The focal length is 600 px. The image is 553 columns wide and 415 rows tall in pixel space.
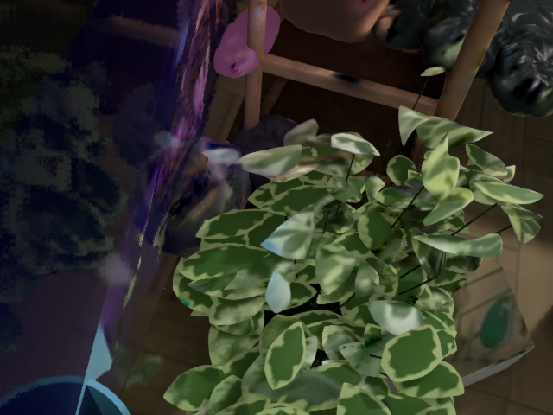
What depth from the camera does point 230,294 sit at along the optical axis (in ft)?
1.64

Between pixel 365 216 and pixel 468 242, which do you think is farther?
pixel 365 216

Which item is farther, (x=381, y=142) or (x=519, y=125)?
(x=519, y=125)

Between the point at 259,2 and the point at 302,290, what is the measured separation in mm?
257

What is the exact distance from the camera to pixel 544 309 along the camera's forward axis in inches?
26.45

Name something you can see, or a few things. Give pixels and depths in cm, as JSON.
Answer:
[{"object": "variegated leaf plant", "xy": [328, 274], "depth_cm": 45.1}]

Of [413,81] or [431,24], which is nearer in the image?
[431,24]

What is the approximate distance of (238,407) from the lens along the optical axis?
438 millimetres

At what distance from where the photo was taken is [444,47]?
53.8 centimetres

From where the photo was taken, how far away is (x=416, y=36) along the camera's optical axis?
0.57m

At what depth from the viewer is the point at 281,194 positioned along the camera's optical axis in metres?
0.54

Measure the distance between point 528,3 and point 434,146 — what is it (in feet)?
0.59

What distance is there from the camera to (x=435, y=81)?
616 millimetres

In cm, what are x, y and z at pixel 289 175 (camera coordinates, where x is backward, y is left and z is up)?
(-49.6, -1.1, 2.6)

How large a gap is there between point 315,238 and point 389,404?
0.495 ft

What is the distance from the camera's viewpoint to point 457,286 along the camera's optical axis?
1.769ft

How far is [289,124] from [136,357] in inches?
11.73

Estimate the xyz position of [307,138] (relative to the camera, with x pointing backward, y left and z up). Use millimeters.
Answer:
(-551, -28, 63)
